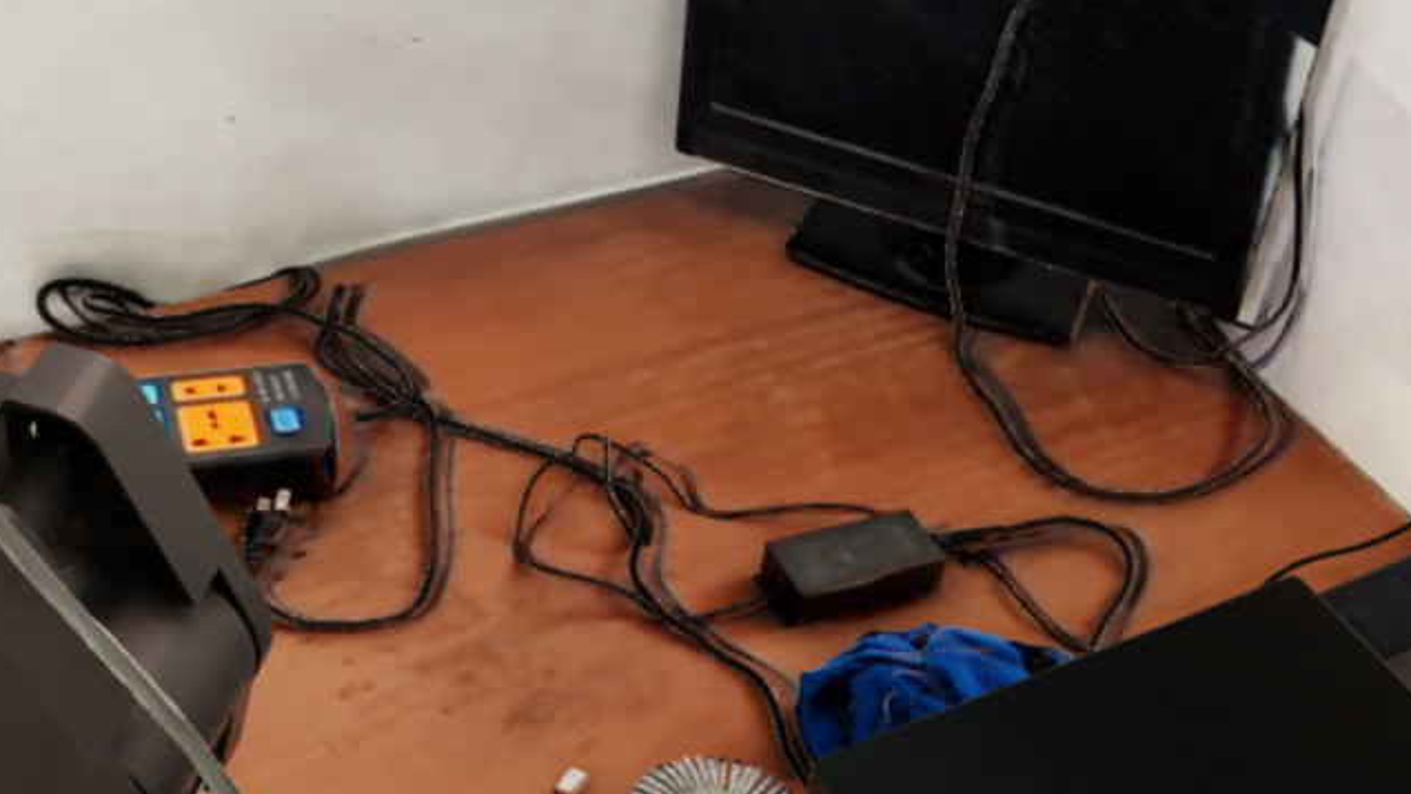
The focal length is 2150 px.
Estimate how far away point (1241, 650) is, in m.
0.77
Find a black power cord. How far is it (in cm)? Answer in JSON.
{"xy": [112, 340], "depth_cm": 126.2}
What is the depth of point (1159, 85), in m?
1.33
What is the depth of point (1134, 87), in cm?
133.2
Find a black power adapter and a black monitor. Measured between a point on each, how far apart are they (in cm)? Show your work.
Black power adapter: at (877, 573), depth ≈ 120.5 cm
Black monitor: at (835, 5), depth ≈ 135.4 cm
Difference in the image plane ≈ 35.5 cm
Depth difference = 135.4 - 120.5 = 14.9 cm
Total distance = √(difference in the image plane² + depth difference²) = √(35.5² + 14.9²) = 38.5 cm
